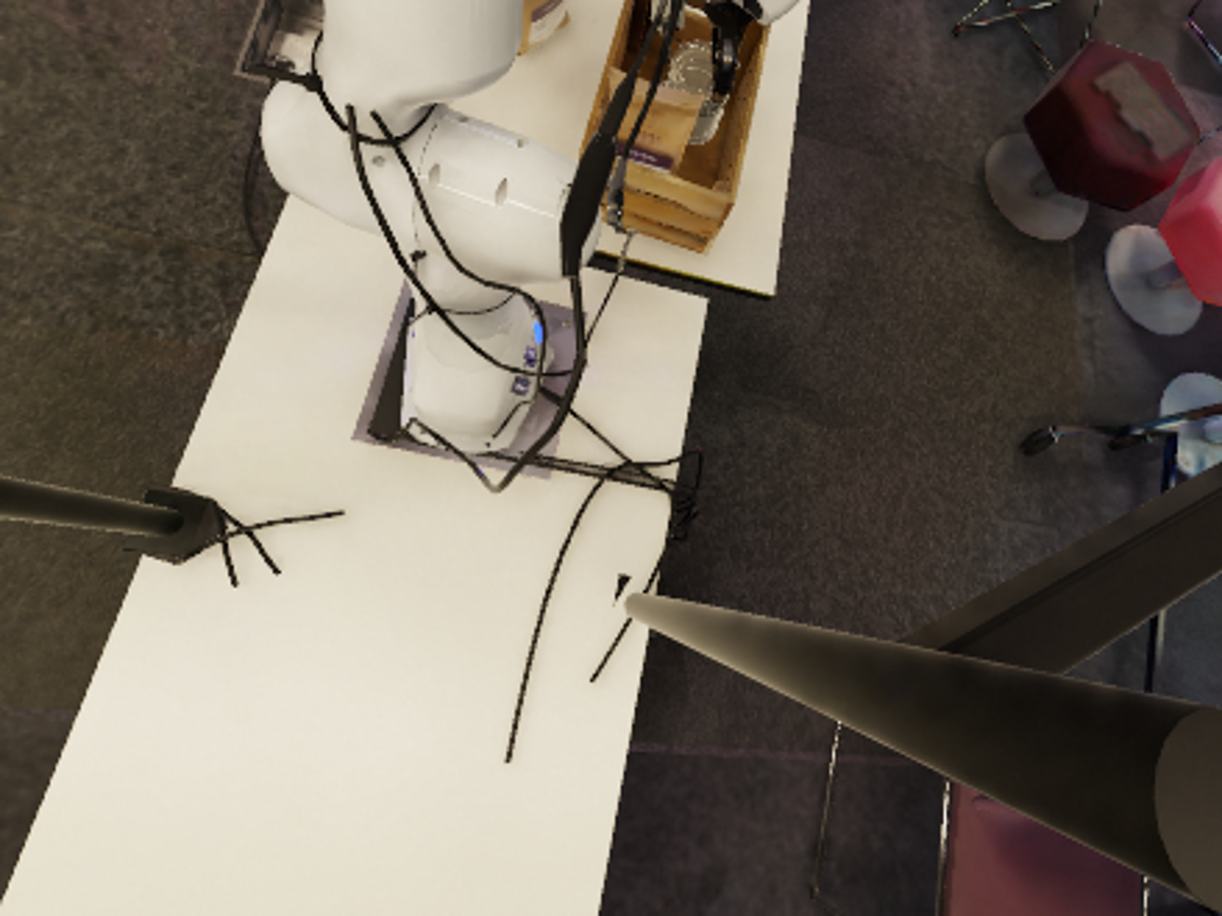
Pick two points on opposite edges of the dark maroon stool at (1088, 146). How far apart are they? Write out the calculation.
Actual span ~ 47.4 cm
Edge pixels: (1038, 96), (1145, 203)
Span in pixels = sqrt((1145 - 1038)**2 + (203 - 96)**2) = 151 px
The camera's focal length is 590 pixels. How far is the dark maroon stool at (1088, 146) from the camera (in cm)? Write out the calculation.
Depth = focal length * actual span / span in pixels = 590 * 47.4 / 151 = 185.2 cm
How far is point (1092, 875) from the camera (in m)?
1.156
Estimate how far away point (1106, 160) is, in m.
1.720
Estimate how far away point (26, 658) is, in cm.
120.3
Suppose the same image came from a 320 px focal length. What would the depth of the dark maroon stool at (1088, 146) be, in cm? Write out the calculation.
Depth = focal length * actual span / span in pixels = 320 * 47.4 / 151 = 100.5 cm
